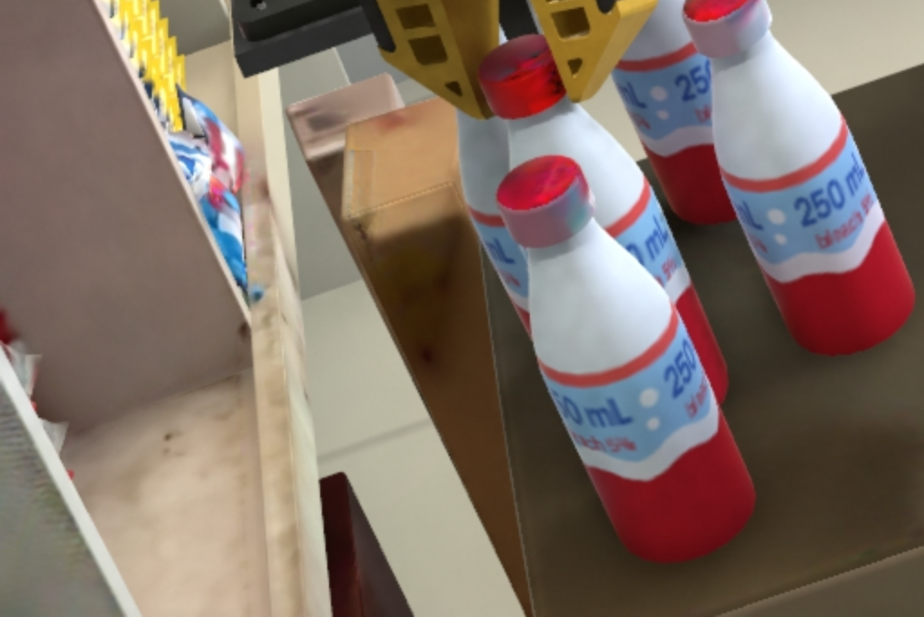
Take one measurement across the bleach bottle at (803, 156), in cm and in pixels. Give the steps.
Real size ≈ 4.4 cm
Edge pixels: (725, 189), (852, 137)
Size in pixels = √((852 − 725)² + (189 − 137)²) = 137 px
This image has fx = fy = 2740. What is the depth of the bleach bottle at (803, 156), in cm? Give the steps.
Depth = focal length × real size / size in pixels = 2740 × 4.4 / 137 = 88.0 cm
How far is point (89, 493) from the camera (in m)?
1.76
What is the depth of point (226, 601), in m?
1.62
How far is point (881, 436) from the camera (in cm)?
84.5
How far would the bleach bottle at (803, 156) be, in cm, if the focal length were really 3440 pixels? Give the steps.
Depth = focal length × real size / size in pixels = 3440 × 4.4 / 137 = 110.5 cm
